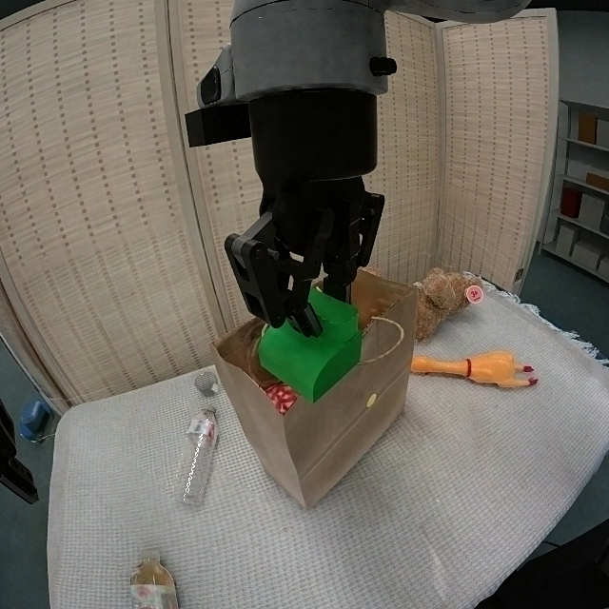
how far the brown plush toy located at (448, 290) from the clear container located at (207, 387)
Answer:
I get 60.5 cm.
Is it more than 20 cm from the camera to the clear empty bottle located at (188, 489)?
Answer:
Yes.
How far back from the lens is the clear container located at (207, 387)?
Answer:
Roughly 65.8 cm from the viewpoint.
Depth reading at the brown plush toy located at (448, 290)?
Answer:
Somewhere near 64.3 cm.
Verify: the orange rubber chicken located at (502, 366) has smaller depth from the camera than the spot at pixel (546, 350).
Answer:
Yes.
